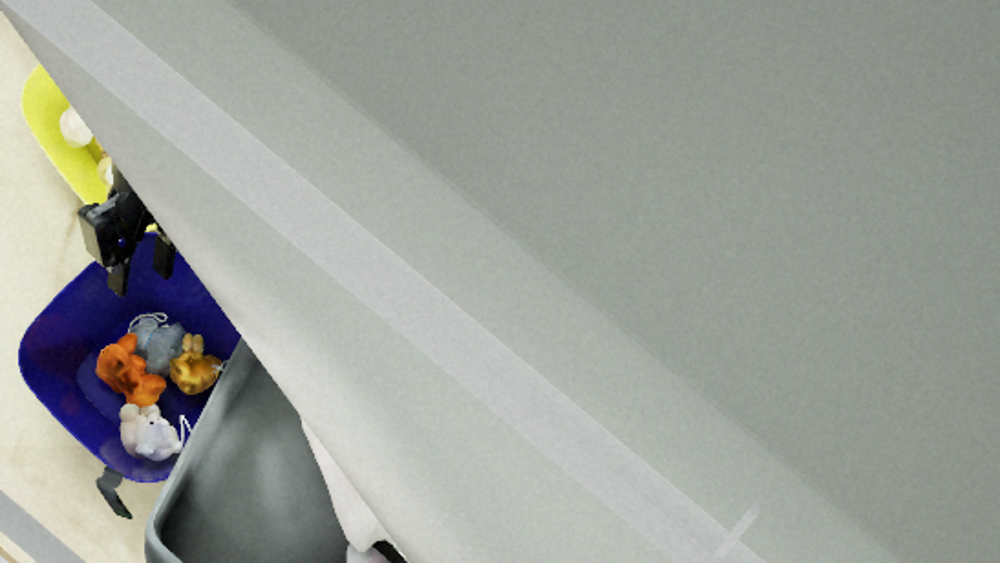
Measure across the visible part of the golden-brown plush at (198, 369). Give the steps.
Actual size ~ 4.1 cm
Opposite edges: (181, 353), (213, 383)
Size in the image = sqrt((213 - 181)**2 + (383 - 353)**2) = 44 px
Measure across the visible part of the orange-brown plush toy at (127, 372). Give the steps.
Actual size ~ 6.7 cm
Opposite edges: (109, 344), (148, 405)
Size in the image = sqrt((148 - 109)**2 + (405 - 344)**2) = 72 px
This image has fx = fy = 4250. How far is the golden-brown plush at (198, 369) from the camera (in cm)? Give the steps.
Depth = focal length * actual size / size in the image = 4250 * 4.1 / 44 = 396.0 cm
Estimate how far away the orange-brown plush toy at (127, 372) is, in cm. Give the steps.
Depth = focal length * actual size / size in the image = 4250 * 6.7 / 72 = 395.5 cm
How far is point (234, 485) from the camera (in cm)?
366.1
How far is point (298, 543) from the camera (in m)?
3.649
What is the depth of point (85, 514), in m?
3.882
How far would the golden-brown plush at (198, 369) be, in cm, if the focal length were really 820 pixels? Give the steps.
Depth = focal length * actual size / size in the image = 820 * 4.1 / 44 = 76.4 cm
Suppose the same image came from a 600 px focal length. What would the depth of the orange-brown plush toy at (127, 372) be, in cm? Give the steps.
Depth = focal length * actual size / size in the image = 600 * 6.7 / 72 = 55.8 cm
